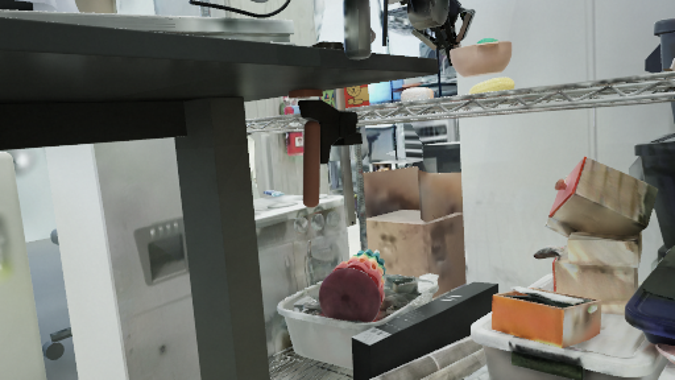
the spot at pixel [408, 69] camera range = 54.6cm.
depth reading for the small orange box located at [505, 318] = 93.1cm.
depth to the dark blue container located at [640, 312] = 82.0cm.
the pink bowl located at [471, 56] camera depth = 101.6cm.
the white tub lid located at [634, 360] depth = 79.8cm.
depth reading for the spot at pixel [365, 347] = 109.2cm.
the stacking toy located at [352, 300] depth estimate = 119.1cm.
